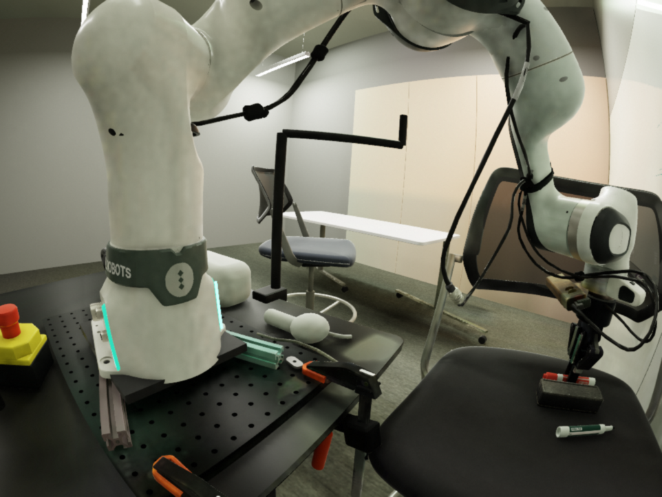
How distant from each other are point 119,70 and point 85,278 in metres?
0.686

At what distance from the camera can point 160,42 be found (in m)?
0.181

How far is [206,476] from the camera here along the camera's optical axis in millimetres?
201

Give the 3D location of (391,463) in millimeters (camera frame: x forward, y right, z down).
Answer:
(320, 77, 274)

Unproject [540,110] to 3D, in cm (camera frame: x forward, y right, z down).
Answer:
(28.3, 25.2, -16.6)

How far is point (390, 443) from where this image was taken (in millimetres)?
340

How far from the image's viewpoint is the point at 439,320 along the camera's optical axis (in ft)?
1.939

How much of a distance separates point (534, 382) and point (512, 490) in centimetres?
28.2

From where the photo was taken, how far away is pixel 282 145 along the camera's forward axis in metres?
0.589

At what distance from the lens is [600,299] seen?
14.86 inches

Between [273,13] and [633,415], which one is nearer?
[273,13]

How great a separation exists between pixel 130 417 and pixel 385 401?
1.476 m

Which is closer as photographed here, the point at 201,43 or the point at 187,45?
the point at 187,45

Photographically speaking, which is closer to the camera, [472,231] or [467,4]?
[467,4]

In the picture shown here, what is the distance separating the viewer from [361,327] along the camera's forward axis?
0.539 metres

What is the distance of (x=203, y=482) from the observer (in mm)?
163

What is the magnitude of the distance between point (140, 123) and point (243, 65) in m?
0.134
